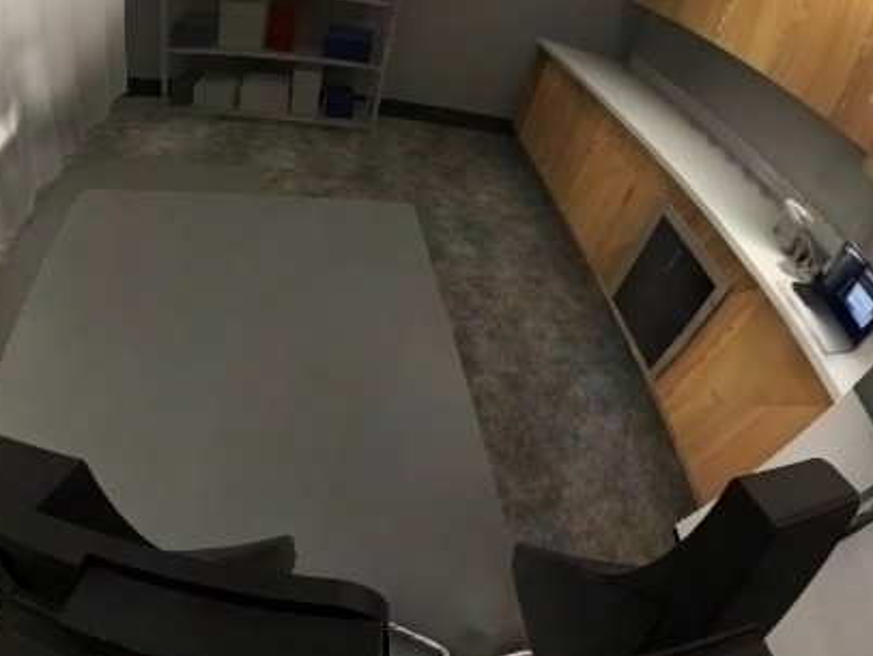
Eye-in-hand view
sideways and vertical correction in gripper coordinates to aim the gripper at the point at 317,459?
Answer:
left by 10.1 centimetres and down by 21.5 centimetres
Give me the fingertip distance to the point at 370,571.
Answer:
approx. 34.3 centimetres
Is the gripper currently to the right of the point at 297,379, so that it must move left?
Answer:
yes
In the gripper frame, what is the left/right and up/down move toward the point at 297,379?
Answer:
left by 13.7 centimetres and down by 16.5 centimetres
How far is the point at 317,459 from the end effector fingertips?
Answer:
approx. 38.3 centimetres
